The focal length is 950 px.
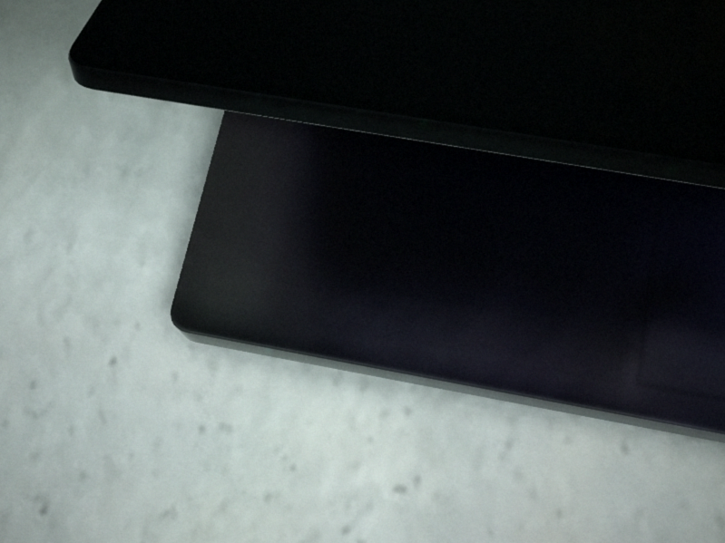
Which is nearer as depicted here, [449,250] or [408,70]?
[408,70]

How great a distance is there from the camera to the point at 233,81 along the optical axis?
5.88 inches

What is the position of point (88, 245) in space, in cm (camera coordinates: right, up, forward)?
(-7.5, 0.7, 25.9)

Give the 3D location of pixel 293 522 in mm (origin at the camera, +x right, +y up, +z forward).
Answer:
(-17, -61, 233)

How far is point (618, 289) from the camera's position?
0.756ft

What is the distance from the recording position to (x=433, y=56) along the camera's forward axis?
15.4cm

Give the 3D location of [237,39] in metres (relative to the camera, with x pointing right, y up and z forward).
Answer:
(-0.021, 0.038, 0.156)

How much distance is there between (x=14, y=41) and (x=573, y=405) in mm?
190

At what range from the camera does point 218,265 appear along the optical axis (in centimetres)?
23.8

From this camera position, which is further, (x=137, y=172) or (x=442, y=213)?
(x=137, y=172)

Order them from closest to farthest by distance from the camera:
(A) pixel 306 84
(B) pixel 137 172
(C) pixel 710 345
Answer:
(A) pixel 306 84
(C) pixel 710 345
(B) pixel 137 172

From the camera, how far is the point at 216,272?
23.7 cm

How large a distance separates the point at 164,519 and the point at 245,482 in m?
0.022

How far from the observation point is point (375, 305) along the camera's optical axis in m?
0.233

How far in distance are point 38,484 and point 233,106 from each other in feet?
0.440

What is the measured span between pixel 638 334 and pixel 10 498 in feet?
0.524

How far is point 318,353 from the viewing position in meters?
0.230

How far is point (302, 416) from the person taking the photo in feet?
0.791

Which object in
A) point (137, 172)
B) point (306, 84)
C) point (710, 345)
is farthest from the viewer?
point (137, 172)

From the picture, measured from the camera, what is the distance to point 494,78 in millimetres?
151

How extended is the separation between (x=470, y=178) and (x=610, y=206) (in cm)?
3.5

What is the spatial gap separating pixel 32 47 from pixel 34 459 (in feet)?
0.395
